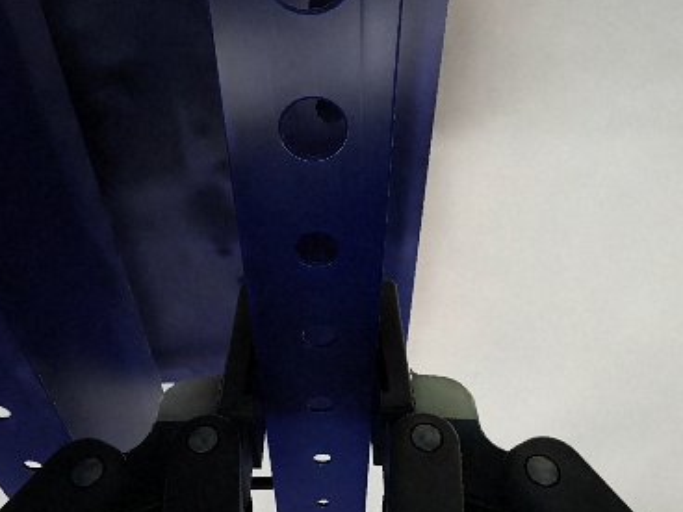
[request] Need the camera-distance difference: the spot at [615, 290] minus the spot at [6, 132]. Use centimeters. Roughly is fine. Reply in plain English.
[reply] The difference in camera distance, the spot at [615, 290] minus the spot at [6, 132], is 11 cm.
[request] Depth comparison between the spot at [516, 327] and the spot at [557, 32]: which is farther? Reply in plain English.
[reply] Comparing the spot at [516, 327] with the spot at [557, 32], the object at greater depth is the spot at [516, 327].
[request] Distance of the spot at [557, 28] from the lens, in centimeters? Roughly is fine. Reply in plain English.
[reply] From where the picture was taken, the spot at [557, 28] is about 15 cm away.
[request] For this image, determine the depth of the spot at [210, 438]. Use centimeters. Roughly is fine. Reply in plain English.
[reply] Measured from the camera, the spot at [210, 438] is 10 cm away.
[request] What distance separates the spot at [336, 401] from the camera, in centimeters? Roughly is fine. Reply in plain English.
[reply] The spot at [336, 401] appears at a camera distance of 12 cm.
